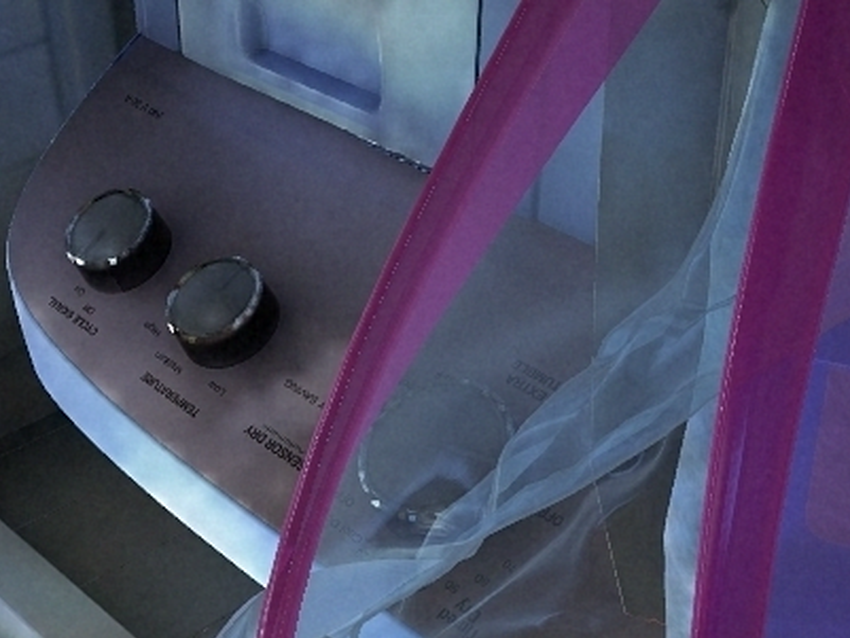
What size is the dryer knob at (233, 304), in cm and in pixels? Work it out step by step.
Physical size: about 5.0 cm
Opposite edges: (178, 341), (266, 282)
Size in pixels = sqrt((266 - 178)^2 + (341 - 282)^2) = 106 px
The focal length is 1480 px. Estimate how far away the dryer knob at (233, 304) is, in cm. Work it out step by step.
Distance from the camera = focal length * physical size / size in pixels = 1480 * 5.0 / 106 = 69.8 cm
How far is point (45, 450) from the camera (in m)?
1.098
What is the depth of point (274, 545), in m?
0.645
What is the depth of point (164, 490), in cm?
71.3
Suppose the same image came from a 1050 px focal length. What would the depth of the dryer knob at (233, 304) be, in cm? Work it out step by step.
Distance from the camera = focal length * physical size / size in pixels = 1050 * 5.0 / 106 = 49.5 cm
